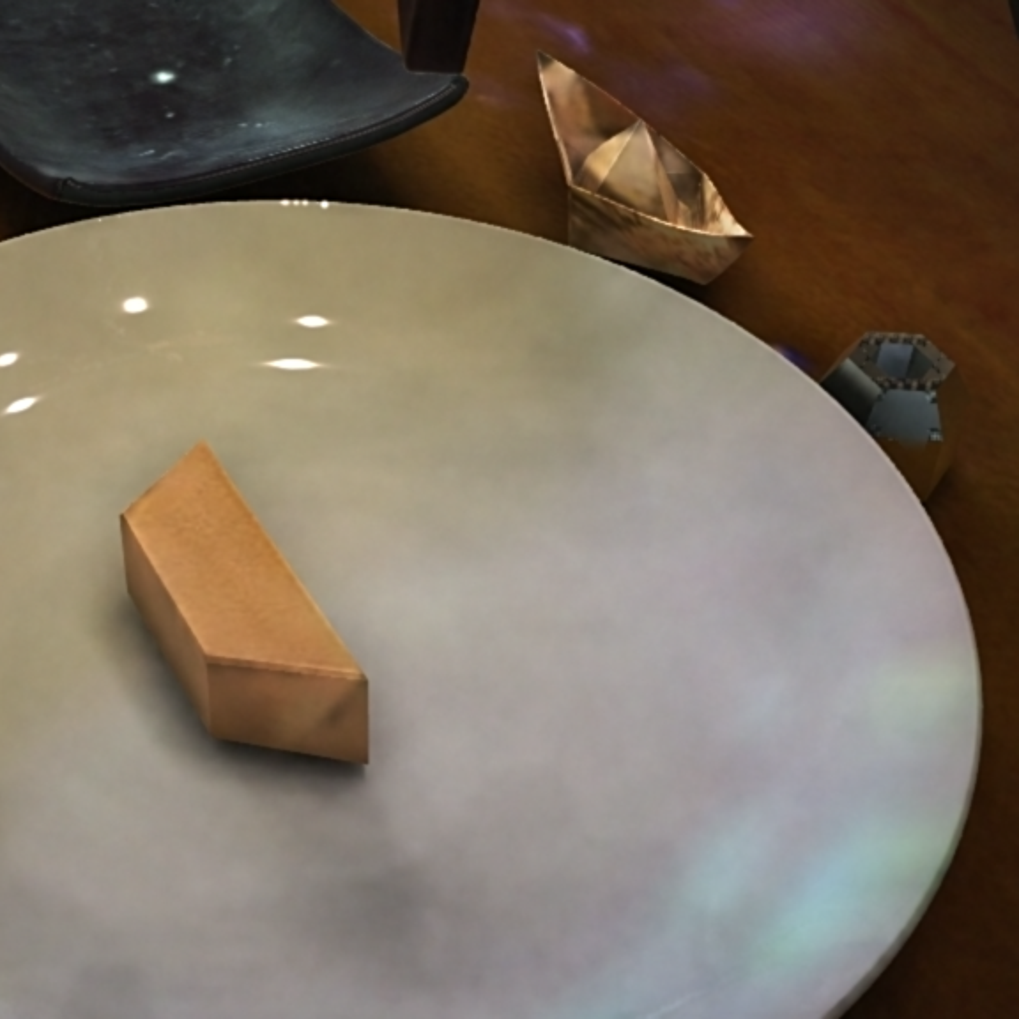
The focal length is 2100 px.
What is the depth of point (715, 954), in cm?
30.7
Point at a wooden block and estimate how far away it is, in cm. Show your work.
Location: (229, 620)
Edge pixels: (143, 493), (323, 757)
Span in pixels = sqrt((323 - 143)^2 + (757 - 493)^2) = 320 px
Actual span ≈ 5.5 cm
Depth = focal length * actual span / span in pixels = 2100 * 5.5 / 320 = 36.1 cm
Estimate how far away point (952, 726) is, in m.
0.33
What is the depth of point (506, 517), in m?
0.39
